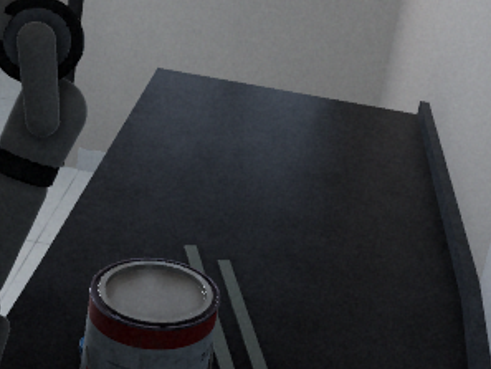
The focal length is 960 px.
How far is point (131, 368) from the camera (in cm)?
102.3
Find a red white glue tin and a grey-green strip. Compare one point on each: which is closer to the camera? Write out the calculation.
Red white glue tin: at (138, 356), depth ≈ 101.8 cm
Grey-green strip: at (235, 298), depth ≈ 148.3 cm
Compare the depths: 101.8 < 148.3
Closer: red white glue tin
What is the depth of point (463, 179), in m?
1.90
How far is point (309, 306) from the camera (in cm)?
151.2
